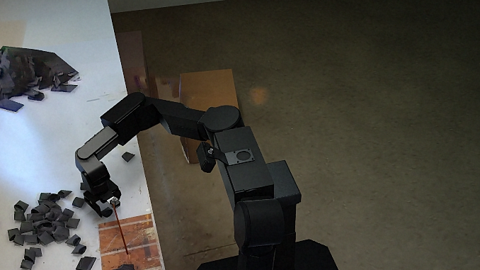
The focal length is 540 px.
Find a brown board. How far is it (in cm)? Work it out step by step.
Location: (140, 236)
Edge pixels: (100, 249), (155, 239)
Apparent size = √((155 - 100)² + (249 - 239)²) = 56 px
True size ≈ 17.8 cm
Distance from the camera = focal length × true size / apparent size = 540 × 17.8 / 56 = 171.6 cm
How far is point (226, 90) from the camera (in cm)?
309.9
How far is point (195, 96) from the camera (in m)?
3.069
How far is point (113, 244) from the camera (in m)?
1.759
